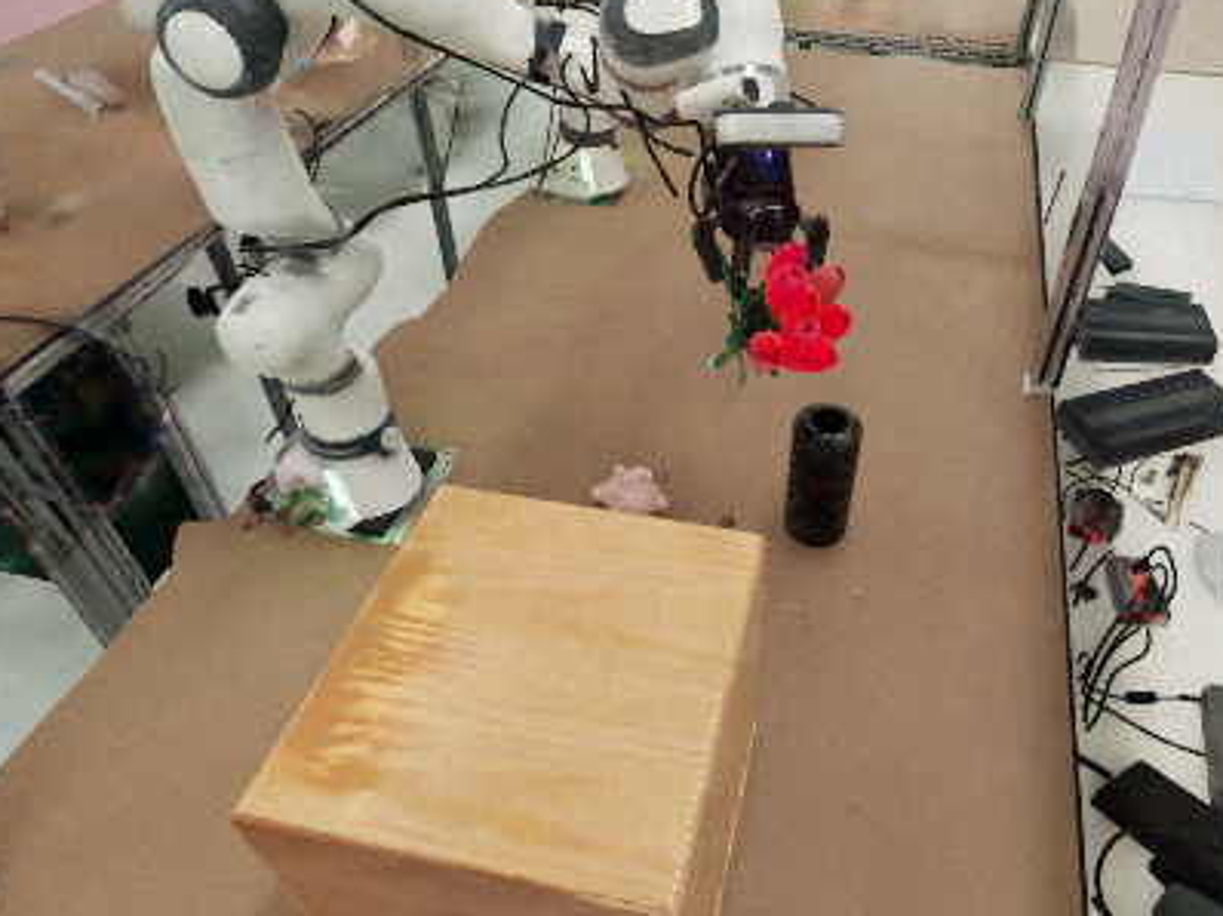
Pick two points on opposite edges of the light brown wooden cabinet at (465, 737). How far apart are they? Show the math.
True span ~ 40.8 cm
Opposite edges: (301, 704), (742, 794)
Apparent span = sqrt((742 - 301)**2 + (794 - 704)**2) = 450 px
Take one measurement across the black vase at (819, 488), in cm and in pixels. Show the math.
True span ~ 21.0 cm
Opposite edges: (811, 547), (831, 403)
Apparent span = sqrt((831 - 811)**2 + (547 - 403)**2) = 145 px
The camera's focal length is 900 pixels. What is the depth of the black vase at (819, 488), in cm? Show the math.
Depth = focal length * true span / apparent span = 900 * 21.0 / 145 = 130.3 cm
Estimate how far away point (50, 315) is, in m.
1.669
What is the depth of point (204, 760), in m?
1.031
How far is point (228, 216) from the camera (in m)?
0.986
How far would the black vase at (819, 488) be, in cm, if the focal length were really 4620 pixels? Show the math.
Depth = focal length * true span / apparent span = 4620 * 21.0 / 145 = 669.1 cm
